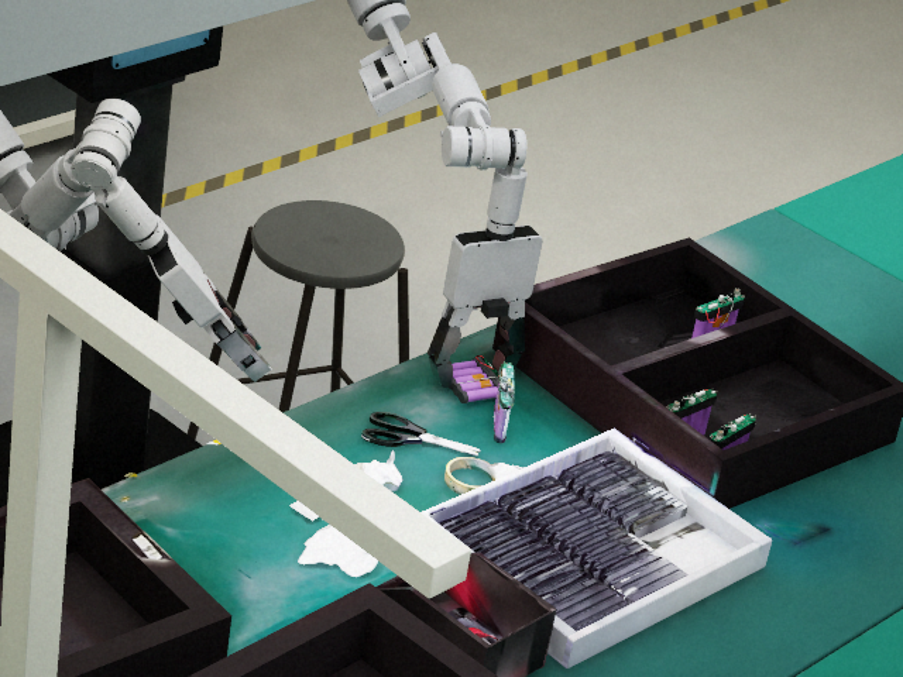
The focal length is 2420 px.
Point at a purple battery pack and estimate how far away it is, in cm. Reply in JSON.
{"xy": [504, 406], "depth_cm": 401.5}
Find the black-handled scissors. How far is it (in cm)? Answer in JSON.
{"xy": [460, 447], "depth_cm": 402.0}
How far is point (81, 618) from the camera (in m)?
3.49
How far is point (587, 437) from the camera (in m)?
4.11
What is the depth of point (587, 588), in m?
3.69
